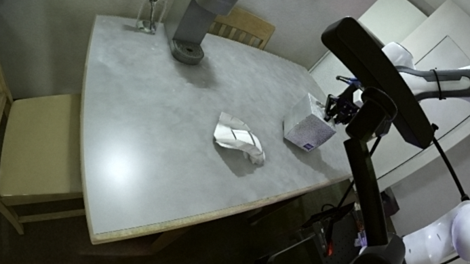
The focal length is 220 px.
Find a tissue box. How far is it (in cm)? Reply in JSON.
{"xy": [312, 114], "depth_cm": 59.5}
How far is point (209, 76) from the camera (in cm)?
66.6
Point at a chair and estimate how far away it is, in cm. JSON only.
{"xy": [53, 162], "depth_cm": 53.9}
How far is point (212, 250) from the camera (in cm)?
116.9
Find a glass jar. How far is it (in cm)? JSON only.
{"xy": [148, 25], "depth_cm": 58.6}
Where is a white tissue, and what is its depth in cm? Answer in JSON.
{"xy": [233, 124], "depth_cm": 57.8}
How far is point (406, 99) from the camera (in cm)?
16.5
